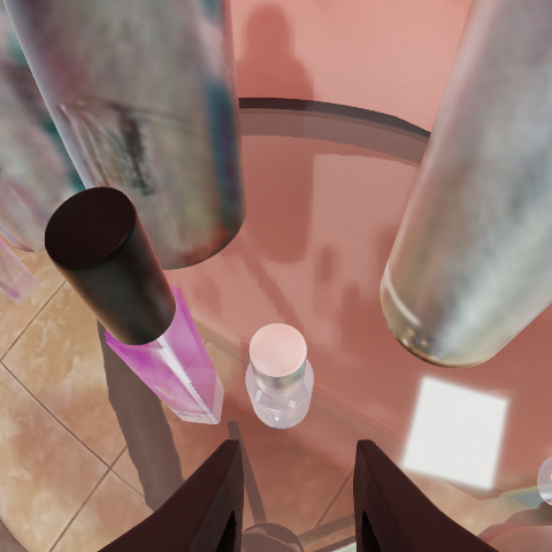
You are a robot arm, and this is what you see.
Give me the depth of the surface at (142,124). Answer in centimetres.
13.6cm

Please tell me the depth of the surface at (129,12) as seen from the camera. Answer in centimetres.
10.2cm

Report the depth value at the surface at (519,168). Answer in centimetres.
8.9cm

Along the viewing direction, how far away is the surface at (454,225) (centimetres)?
11.8cm

